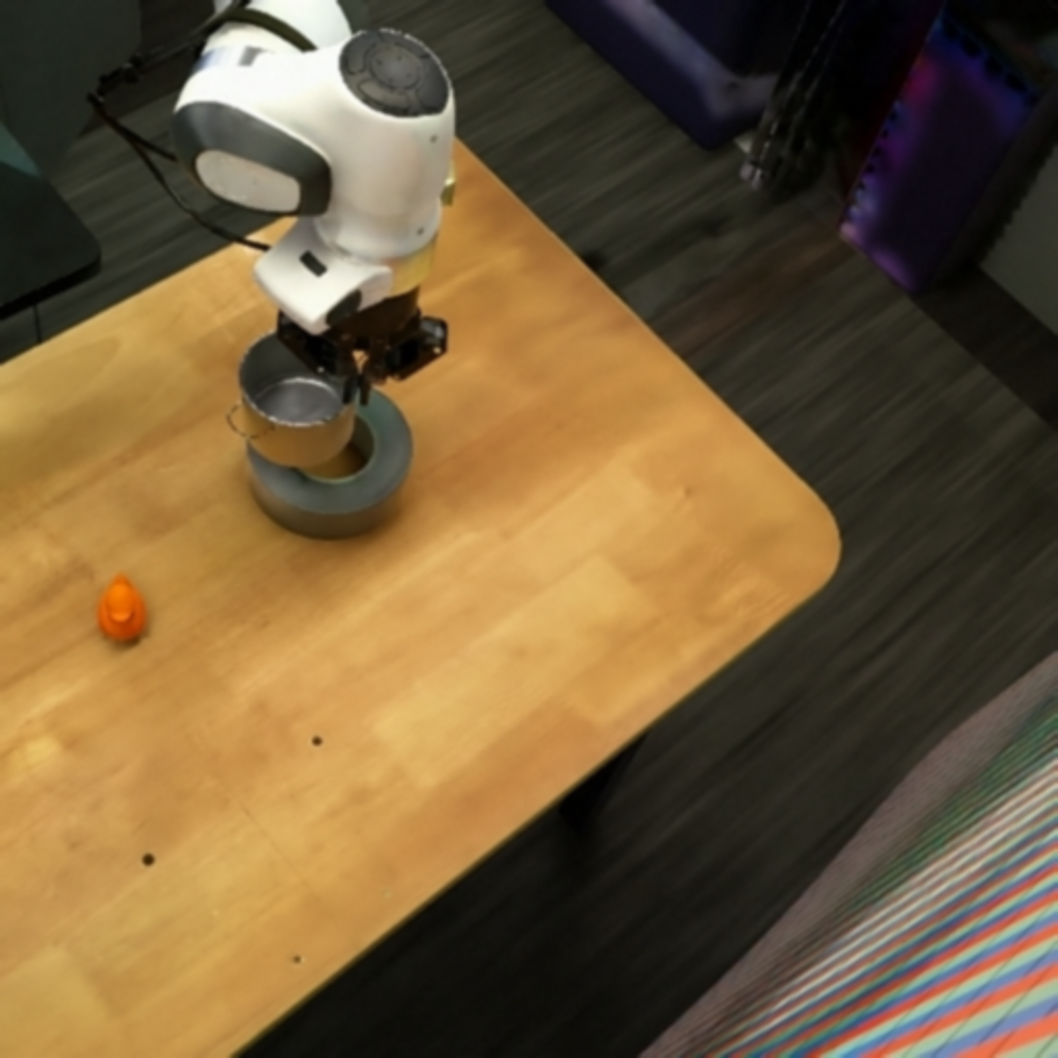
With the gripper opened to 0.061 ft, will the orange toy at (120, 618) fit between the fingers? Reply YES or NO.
NO

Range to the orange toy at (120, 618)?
The depth is 4.1 ft.

